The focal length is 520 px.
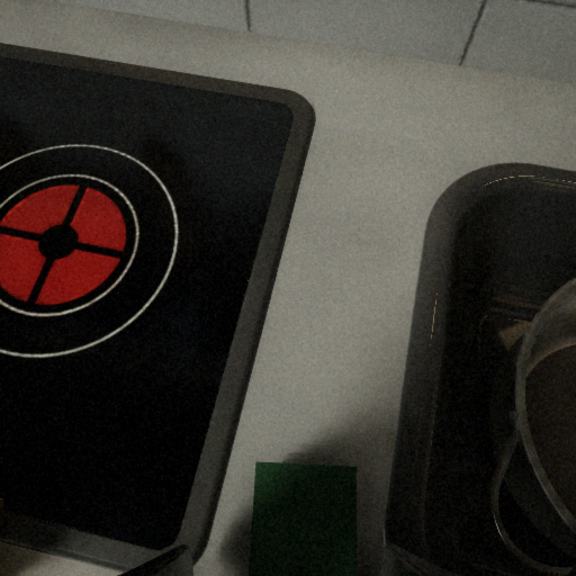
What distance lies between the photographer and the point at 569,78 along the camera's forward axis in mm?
231

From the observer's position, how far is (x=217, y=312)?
188 millimetres

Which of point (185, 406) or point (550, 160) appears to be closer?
point (185, 406)

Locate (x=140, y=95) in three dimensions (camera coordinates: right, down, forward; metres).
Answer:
(-0.064, -0.084, 0.228)

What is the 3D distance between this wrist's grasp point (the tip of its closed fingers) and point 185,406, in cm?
5.7

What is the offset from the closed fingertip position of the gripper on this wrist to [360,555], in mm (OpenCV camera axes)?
(23, 6, 13)

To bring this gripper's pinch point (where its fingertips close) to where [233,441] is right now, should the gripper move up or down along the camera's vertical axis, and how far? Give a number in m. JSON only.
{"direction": "up", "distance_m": 0.025}

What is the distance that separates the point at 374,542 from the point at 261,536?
0.050m

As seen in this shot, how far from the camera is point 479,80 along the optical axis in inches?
9.23

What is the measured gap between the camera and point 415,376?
0.177 metres

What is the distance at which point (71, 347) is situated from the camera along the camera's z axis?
0.603 feet

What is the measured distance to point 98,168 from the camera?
0.213 metres

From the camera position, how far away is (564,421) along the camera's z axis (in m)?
0.230

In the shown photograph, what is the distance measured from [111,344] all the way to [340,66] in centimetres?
15.8

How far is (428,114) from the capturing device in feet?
0.746

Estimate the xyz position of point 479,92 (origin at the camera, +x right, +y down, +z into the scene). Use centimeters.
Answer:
(8.5, -8.6, 23.2)

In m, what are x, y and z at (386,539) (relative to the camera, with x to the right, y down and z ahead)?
(0.030, 0.076, 0.159)

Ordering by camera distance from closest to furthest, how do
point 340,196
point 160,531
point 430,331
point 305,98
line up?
point 160,531
point 430,331
point 340,196
point 305,98

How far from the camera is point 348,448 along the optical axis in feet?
0.568

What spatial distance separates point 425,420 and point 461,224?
7.9 centimetres

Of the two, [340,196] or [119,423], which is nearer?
[119,423]

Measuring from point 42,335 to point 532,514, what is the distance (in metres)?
0.195

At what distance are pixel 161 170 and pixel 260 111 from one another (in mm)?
49

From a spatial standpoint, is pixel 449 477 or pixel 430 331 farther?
pixel 449 477

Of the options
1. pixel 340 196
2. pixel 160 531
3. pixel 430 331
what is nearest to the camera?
pixel 160 531

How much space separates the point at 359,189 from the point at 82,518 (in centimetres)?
15.3

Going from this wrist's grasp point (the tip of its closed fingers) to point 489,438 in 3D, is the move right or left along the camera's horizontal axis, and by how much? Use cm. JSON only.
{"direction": "right", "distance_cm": 8.9}
